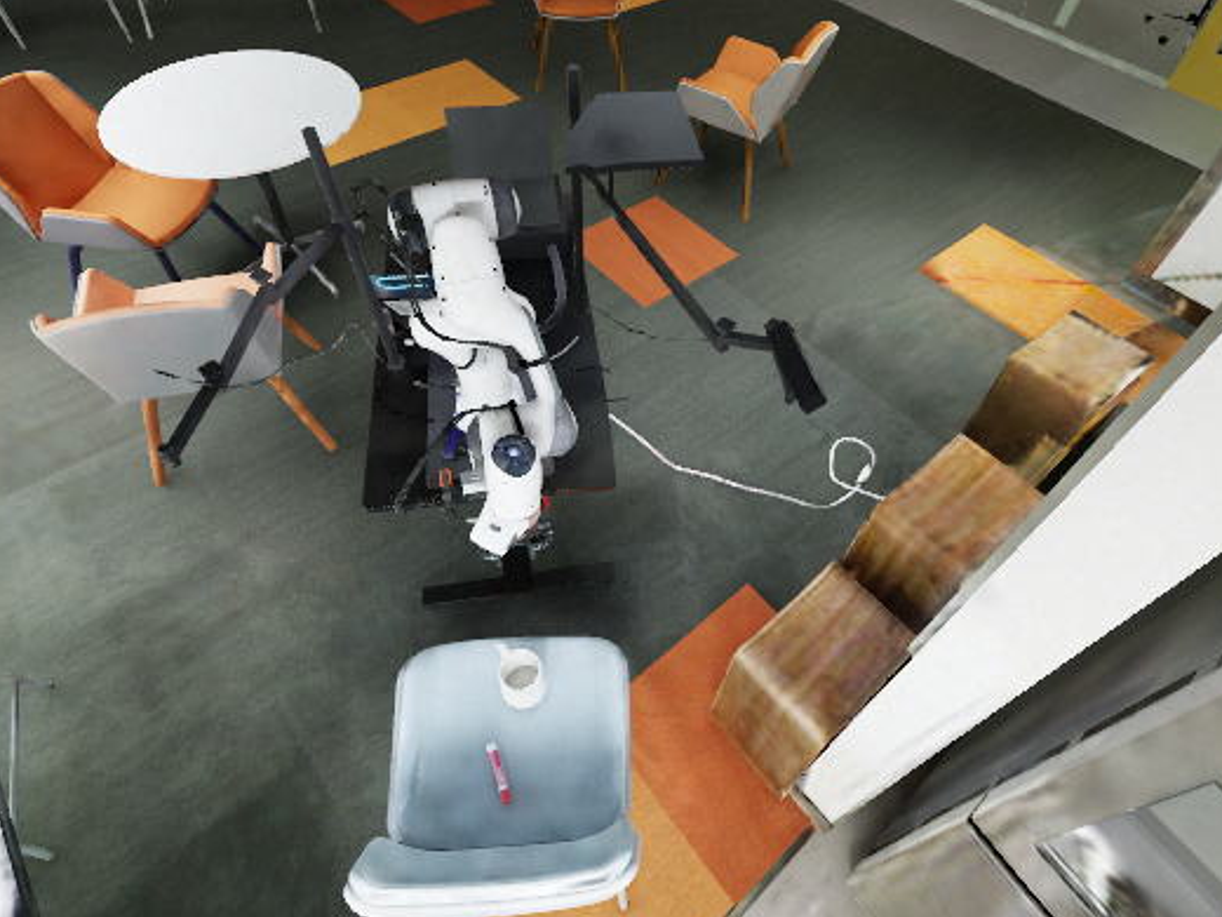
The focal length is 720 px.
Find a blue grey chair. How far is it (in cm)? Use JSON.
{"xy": [586, 819], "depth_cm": 143.4}
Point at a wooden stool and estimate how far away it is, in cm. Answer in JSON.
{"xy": [1056, 393], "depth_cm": 243.3}
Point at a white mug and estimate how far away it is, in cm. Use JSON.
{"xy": [527, 692], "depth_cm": 149.6}
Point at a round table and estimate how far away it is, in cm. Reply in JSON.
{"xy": [262, 158], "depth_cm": 253.7}
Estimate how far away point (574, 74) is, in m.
1.54
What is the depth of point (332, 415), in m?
2.77
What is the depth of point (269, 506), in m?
2.51
